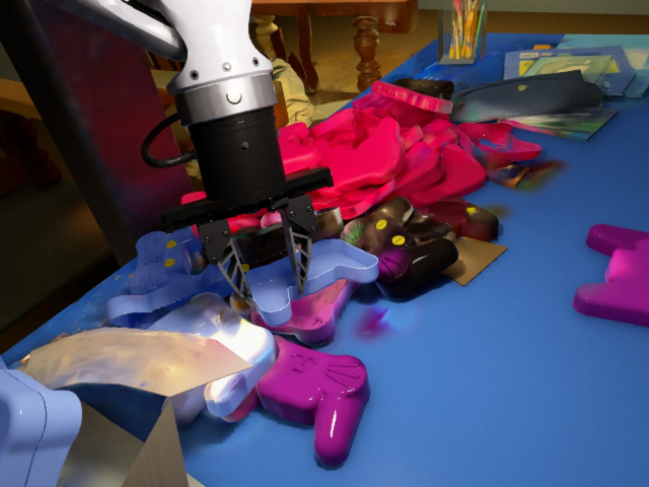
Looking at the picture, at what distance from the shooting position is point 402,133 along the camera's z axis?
0.688 m

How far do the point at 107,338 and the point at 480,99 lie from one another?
25.04 inches

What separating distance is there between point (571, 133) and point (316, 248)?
0.431m

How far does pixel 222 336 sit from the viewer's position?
0.428m

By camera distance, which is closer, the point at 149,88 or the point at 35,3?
the point at 35,3

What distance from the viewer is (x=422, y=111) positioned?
73.8 cm

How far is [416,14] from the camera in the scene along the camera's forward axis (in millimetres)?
1309

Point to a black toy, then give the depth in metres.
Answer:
(407, 256), 0.483 metres

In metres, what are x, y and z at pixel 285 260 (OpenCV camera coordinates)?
(-0.040, 0.017, 0.502)

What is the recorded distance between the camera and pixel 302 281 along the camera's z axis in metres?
0.429

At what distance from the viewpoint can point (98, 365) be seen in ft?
1.236

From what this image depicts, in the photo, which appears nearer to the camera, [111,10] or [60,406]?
[111,10]

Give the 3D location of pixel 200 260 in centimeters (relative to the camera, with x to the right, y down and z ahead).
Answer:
(-14.7, 2.0, 57.5)

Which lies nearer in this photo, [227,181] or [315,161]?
[227,181]

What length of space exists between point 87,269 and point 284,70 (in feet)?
2.336

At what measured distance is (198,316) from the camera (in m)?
0.452

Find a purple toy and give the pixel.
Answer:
(316, 402)

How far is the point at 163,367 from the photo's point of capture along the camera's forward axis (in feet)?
1.212

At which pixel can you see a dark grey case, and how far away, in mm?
(580, 92), 746 mm

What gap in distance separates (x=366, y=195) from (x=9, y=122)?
3.355ft
